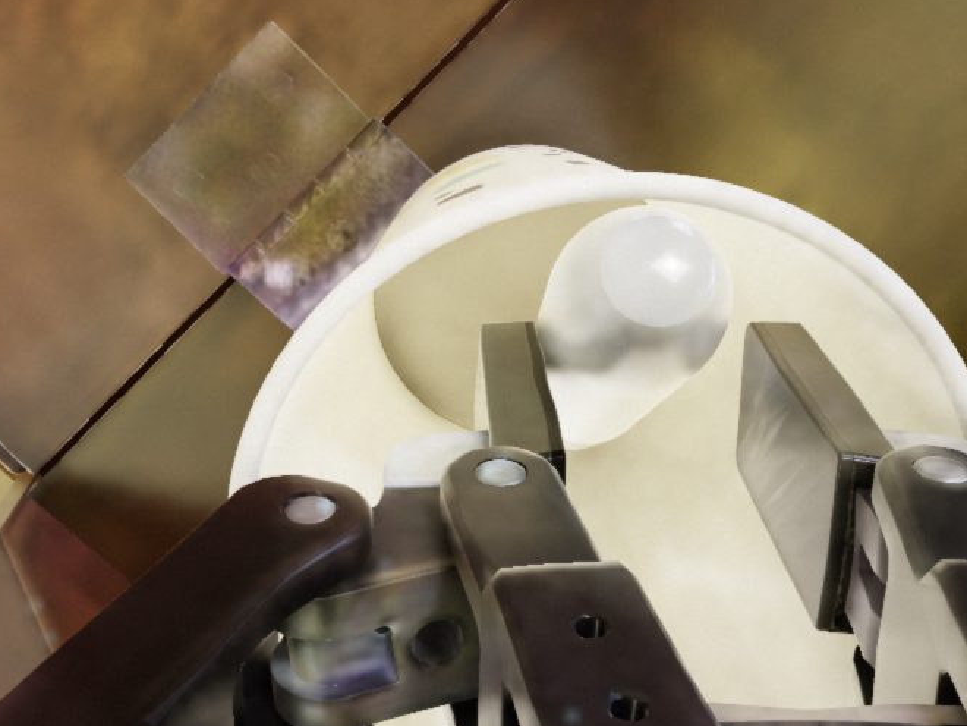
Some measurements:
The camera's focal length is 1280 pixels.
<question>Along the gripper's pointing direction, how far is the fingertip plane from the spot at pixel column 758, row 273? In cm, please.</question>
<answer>~2.8 centimetres</answer>
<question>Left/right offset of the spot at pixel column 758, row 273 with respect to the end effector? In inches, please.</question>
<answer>0.9 inches right</answer>
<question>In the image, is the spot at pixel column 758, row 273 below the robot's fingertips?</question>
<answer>no</answer>
